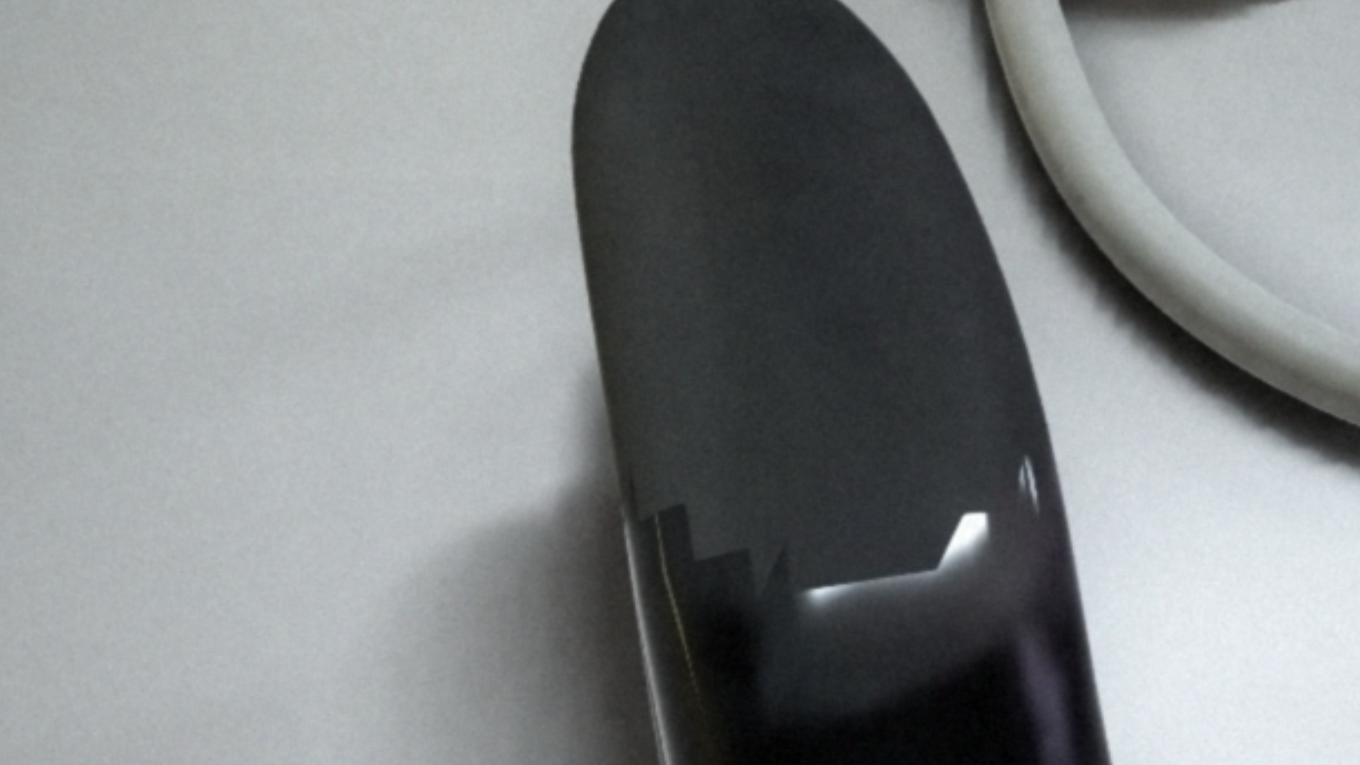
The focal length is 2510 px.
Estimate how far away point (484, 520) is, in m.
0.279
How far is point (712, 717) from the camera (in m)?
0.207
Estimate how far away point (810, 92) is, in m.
0.232
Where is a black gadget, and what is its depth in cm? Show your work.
Position in the image: (850, 494)
Endpoints: (649, 688), (1083, 605)
Apparent size = √((1083 - 649)² + (688 - 605)²) = 442 px
Physical size ≈ 3.7 cm
Depth = focal length × physical size / apparent size = 2510 × 3.7 / 442 = 21.0 cm
